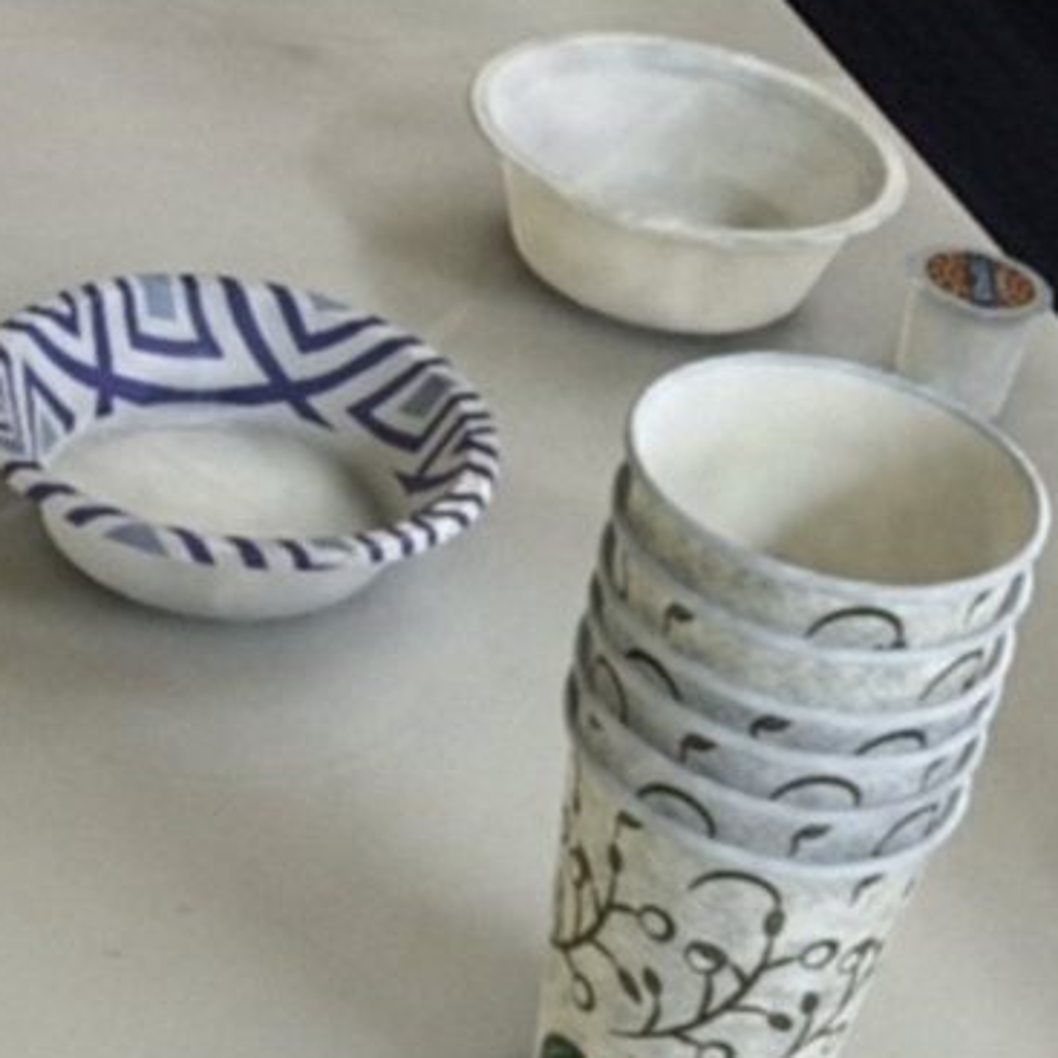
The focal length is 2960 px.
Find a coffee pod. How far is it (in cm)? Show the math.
Location: (967, 344)
Edges: (910, 297), (1023, 351)
Span in pixels = sqrt((1023 - 910)**2 + (351 - 297)**2) = 125 px
Real span ~ 4.2 cm
Distance = focal length * real span / span in pixels = 2960 * 4.2 / 125 = 99.5 cm
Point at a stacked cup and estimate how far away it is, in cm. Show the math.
Location: (825, 465)
Edges: (625, 450), (1037, 553)
Span in pixels = sqrt((1037 - 625)**2 + (553 - 450)**2) = 425 px
Real span ~ 8.4 cm
Distance = focal length * real span / span in pixels = 2960 * 8.4 / 425 = 58.5 cm
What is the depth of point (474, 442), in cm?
84.8
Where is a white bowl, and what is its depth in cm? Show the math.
Location: (624, 145)
Edges: (481, 136), (861, 231)
Span in pixels = sqrt((861 - 481)**2 + (231 - 136)**2) = 392 px
Real span ~ 13.1 cm
Distance = focal length * real span / span in pixels = 2960 * 13.1 / 392 = 98.9 cm
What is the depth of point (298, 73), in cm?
112.8
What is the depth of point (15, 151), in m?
1.020
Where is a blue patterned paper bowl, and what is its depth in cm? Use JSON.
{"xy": [154, 456], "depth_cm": 86.8}
